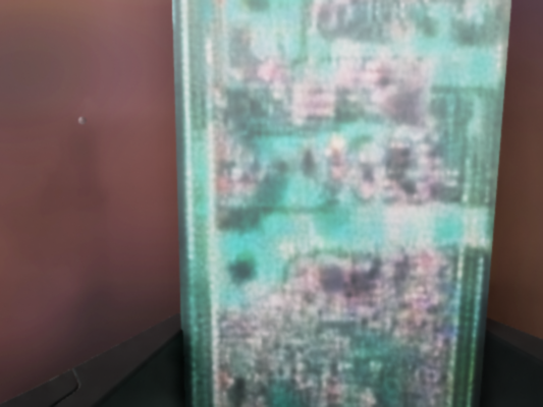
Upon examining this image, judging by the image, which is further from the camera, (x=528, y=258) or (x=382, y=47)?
(x=528, y=258)

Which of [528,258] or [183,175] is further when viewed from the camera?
[528,258]

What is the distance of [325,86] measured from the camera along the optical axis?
84 millimetres

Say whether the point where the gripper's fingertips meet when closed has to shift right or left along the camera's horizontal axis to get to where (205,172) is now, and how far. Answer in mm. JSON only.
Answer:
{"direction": "left", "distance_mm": 24}

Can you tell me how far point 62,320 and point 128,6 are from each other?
92 millimetres

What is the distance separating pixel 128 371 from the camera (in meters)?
0.071

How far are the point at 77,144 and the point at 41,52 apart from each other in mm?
26

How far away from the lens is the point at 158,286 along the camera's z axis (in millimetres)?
133

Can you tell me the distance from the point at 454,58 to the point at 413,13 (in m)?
0.011

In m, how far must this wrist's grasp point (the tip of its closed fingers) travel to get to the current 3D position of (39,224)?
0.086

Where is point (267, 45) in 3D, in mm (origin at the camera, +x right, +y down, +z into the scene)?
(-1, -29, 83)

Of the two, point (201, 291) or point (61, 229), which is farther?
point (61, 229)

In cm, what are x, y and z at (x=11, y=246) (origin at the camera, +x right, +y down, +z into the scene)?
(-7.5, 1.3, 13.4)

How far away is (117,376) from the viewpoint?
0.069m

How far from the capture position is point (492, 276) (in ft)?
0.416

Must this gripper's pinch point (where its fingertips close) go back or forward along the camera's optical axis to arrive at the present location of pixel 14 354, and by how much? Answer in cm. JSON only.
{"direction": "forward", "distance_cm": 3.3}

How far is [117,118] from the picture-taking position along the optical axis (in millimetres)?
126

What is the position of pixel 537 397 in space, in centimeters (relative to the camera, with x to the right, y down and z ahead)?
(4.5, 3.3, 7.4)

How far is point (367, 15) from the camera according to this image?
8.1cm

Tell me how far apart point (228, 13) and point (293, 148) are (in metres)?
0.027

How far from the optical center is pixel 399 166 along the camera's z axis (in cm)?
8.5

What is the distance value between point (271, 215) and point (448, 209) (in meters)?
0.034

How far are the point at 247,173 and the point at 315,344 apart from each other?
3.7 cm

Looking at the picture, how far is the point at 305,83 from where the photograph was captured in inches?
3.30

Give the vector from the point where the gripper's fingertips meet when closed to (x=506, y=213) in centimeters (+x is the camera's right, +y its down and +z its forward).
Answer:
(5.5, -2.9, 1.8)
